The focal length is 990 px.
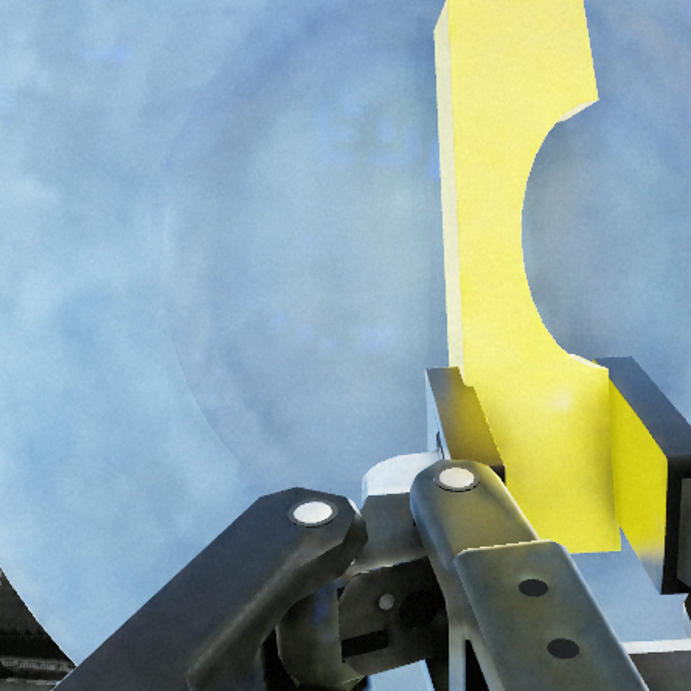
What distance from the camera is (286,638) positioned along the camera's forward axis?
0.122 m

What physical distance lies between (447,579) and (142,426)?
0.319 ft

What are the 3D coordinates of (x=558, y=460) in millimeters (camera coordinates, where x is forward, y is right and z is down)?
(160, 34, 18)

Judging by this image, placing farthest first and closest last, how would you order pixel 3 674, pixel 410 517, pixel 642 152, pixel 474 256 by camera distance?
pixel 3 674
pixel 642 152
pixel 474 256
pixel 410 517

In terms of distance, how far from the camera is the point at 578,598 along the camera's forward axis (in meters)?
0.093

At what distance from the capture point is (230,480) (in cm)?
19.9

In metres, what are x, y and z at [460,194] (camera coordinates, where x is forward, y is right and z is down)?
(0.156, 0.018, -0.024)

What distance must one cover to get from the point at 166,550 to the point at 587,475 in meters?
0.075

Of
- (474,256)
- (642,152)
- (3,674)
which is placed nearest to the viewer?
(474,256)

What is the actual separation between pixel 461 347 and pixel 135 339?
6.8cm

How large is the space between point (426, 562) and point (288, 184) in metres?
0.102

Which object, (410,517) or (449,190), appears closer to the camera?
(410,517)

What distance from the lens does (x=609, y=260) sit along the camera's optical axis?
202 millimetres

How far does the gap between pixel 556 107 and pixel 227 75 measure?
0.070 meters

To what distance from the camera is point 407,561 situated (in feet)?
0.391

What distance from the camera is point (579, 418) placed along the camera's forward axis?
0.159 metres

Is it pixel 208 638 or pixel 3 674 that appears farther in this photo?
pixel 3 674

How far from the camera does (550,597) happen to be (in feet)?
0.308

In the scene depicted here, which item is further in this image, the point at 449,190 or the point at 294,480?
the point at 294,480

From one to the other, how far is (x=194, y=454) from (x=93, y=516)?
0.102 ft

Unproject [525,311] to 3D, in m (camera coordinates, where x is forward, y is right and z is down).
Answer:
(0.158, 0.029, -0.005)

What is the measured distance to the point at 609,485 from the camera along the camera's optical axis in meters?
0.160

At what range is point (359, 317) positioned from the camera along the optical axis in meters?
0.203
